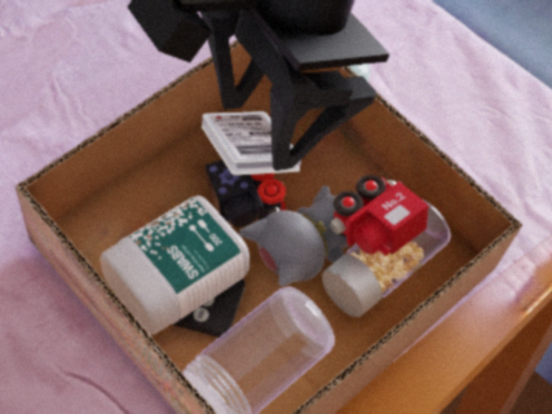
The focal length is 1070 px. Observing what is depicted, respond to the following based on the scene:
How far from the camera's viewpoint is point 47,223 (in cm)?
70.1

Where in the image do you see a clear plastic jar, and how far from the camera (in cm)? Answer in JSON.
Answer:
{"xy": [281, 343], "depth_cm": 67.8}

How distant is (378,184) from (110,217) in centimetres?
19.9

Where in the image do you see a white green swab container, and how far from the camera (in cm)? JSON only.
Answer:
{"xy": [173, 247], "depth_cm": 71.4}

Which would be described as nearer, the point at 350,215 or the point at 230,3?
the point at 230,3

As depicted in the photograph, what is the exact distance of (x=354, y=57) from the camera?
0.614 meters

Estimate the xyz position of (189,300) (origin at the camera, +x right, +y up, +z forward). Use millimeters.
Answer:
(-57, -62, 709)

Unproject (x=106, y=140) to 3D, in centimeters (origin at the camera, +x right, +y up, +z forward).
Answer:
(-11.9, 4.7, 74.9)

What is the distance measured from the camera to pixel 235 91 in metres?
0.709

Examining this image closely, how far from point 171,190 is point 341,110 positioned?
0.199m

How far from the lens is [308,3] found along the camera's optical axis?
605 millimetres

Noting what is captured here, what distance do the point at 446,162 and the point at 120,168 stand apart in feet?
0.785

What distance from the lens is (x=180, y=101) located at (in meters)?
0.788

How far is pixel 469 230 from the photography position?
2.535 ft

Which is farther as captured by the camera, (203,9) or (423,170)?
(423,170)

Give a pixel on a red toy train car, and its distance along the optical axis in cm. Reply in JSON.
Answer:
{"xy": [384, 230], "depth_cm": 71.4}

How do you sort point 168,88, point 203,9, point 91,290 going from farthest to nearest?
point 168,88 → point 91,290 → point 203,9

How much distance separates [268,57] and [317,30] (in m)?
0.033

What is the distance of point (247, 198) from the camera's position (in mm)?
770

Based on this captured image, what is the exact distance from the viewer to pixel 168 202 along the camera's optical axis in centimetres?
79.2

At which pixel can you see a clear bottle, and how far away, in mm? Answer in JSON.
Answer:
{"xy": [393, 272], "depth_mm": 730}
